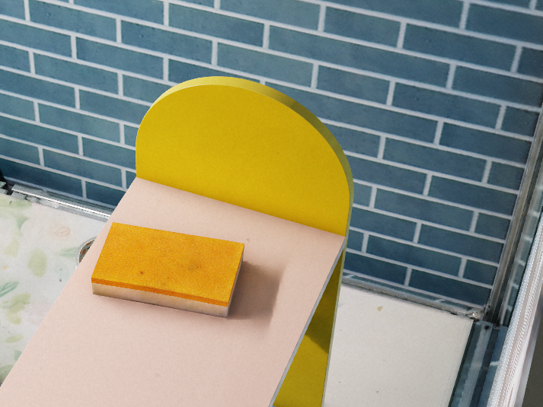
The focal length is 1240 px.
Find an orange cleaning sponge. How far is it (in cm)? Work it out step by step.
Pixel: (183, 277)
Edge pixels: (99, 256), (236, 281)
Span in the image = sqrt((236 - 99)^2 + (281 - 256)^2) = 139 px
Real span: about 11.7 cm
Depth = focal length * real span / span in the image = 1240 * 11.7 / 139 = 104.4 cm
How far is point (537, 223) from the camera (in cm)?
145.4
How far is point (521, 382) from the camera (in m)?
0.356
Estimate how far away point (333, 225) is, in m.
1.078
